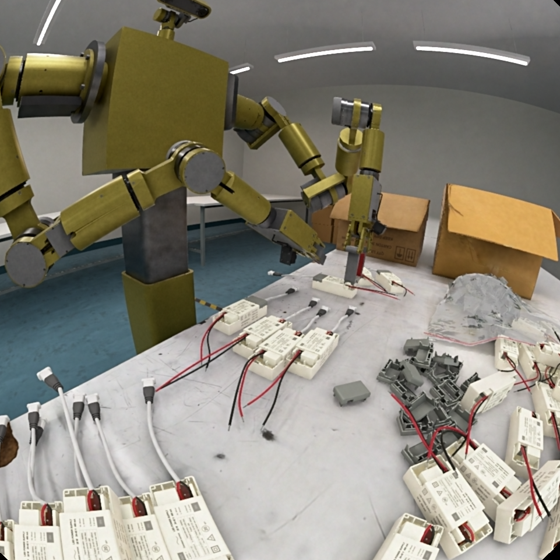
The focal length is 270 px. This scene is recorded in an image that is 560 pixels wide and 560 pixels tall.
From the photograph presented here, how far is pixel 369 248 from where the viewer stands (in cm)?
57.7

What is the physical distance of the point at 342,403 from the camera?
0.29 meters

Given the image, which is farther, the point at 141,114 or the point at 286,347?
the point at 141,114

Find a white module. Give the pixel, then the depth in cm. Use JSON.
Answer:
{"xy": [340, 289], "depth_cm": 60.9}

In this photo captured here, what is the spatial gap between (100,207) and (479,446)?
0.52 meters

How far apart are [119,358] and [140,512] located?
1.61 metres

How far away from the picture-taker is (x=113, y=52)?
0.30 m

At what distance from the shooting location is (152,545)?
0.340 ft

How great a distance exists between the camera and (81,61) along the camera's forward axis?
0.889 feet

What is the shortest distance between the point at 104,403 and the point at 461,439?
1.333 ft

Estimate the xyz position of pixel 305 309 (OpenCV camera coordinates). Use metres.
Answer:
(0.049, 0.056, 0.517)

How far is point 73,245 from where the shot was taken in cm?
30.0

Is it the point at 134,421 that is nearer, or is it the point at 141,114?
the point at 134,421

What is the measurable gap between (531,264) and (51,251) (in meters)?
1.20

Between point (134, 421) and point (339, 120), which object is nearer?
point (134, 421)

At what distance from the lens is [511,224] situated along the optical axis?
574mm

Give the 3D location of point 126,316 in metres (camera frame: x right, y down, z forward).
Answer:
(-1.235, 0.297, 1.924)

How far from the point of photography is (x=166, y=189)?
0.35 meters
